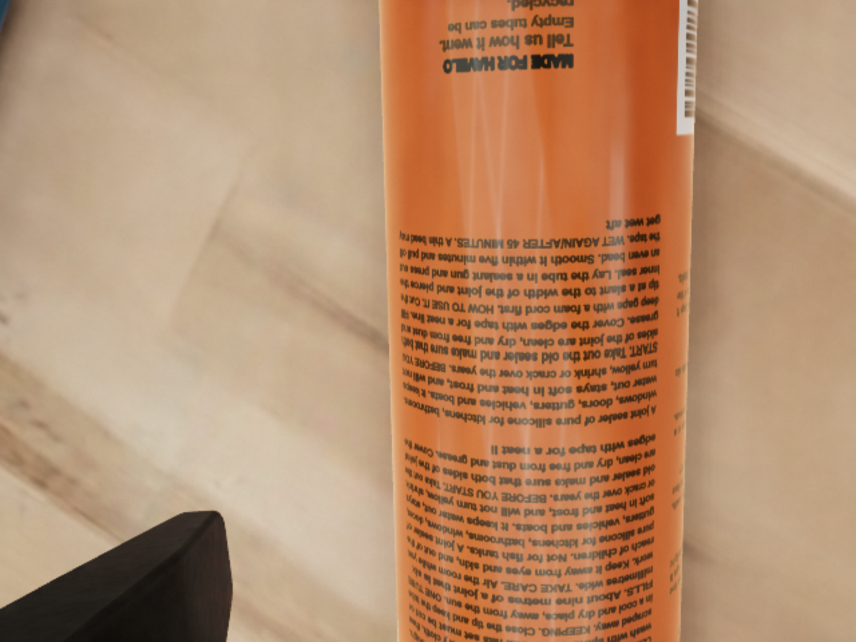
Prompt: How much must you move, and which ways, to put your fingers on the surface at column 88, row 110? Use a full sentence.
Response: Move 3.4 inches to the left, 1.3 inches up and 4.2 inches forward.

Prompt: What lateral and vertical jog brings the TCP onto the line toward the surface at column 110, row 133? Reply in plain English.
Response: 3.2 inches to the left and 1.1 inches up, then it's aligned.

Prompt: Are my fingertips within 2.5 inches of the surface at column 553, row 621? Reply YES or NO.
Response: YES

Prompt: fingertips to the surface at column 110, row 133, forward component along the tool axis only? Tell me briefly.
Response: Something like 4.2 inches.

